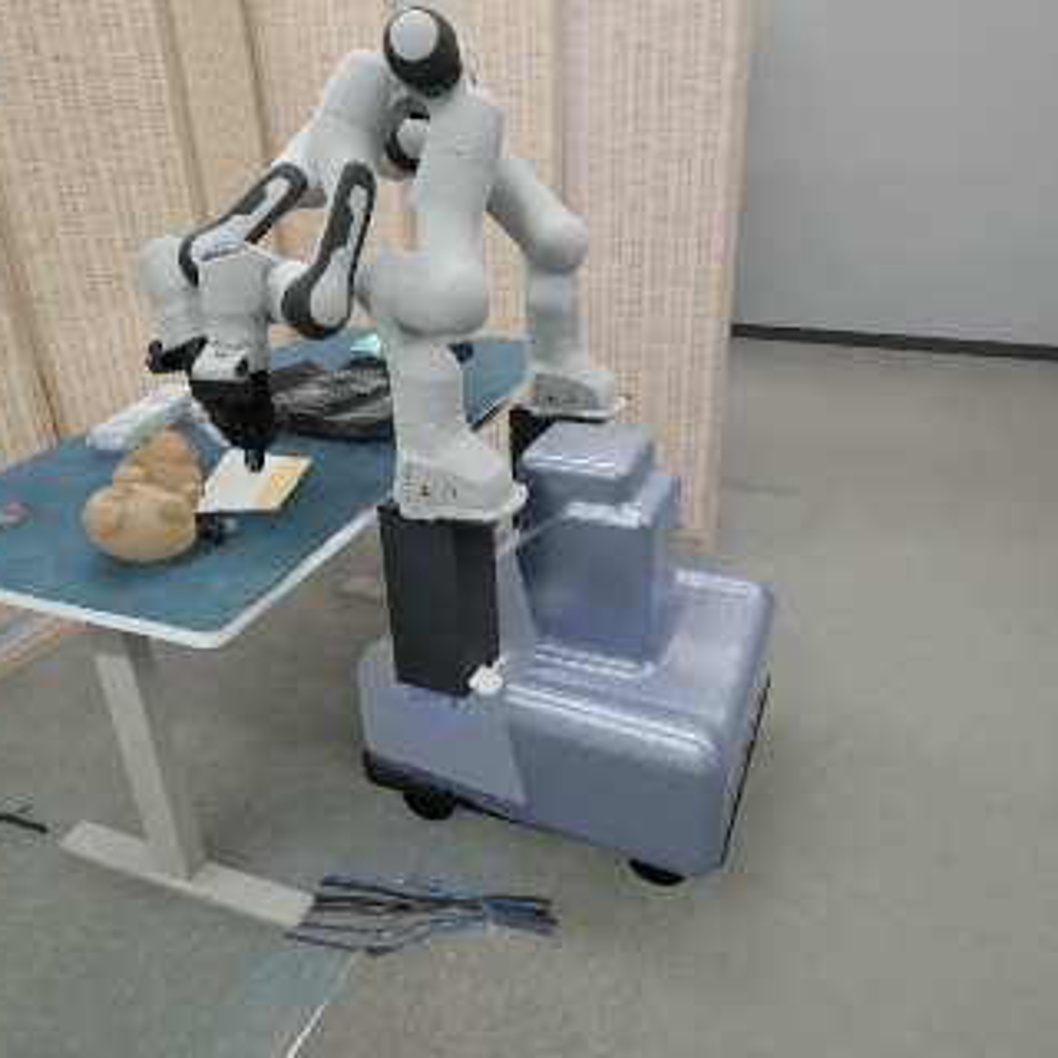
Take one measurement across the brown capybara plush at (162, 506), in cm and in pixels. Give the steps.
Actual span ≈ 15.6 cm
Edge pixels: (116, 466), (195, 535)
Span in the image = √((195 - 116)² + (535 - 466)²) = 105 px
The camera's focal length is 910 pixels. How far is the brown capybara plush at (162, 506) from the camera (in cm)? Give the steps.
Depth = focal length · actual span / span in the image = 910 · 15.6 / 105 = 135.2 cm
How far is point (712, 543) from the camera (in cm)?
284.6
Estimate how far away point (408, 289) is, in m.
1.291
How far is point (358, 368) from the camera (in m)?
2.160
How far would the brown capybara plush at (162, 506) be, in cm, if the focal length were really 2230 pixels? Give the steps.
Depth = focal length · actual span / span in the image = 2230 · 15.6 / 105 = 331.3 cm
